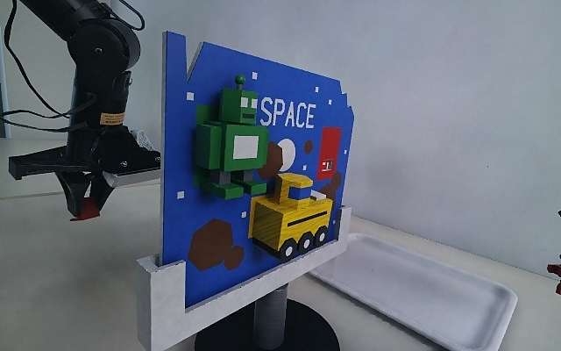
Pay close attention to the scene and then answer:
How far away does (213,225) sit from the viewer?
0.191 meters

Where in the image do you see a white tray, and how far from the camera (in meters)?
(400, 290), 0.389 meters

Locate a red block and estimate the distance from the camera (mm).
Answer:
(91,209), 416 mm

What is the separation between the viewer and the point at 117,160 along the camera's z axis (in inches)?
13.03

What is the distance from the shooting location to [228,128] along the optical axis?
0.513 ft

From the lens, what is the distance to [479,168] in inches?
20.52

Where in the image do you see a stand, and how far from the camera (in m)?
(249, 323), 0.283 m

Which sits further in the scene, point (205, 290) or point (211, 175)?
point (205, 290)

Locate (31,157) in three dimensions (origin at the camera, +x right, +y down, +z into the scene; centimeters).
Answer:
(-29.1, -2.1, 34.1)

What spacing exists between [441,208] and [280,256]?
48.4 cm

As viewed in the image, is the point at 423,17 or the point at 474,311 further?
the point at 423,17

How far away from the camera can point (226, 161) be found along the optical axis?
16.0cm

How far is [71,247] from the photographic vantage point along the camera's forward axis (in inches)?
17.69

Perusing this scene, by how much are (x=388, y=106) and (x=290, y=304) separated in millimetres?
480

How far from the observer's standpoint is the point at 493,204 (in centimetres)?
51.1

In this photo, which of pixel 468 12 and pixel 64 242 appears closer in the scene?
pixel 64 242

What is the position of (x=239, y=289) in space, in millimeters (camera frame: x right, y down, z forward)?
(-30, 83, 212)

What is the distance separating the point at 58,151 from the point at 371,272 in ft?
1.502

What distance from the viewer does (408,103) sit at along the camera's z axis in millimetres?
598

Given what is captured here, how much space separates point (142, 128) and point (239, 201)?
1.623m

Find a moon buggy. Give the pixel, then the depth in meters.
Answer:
(298,208), 0.209 meters
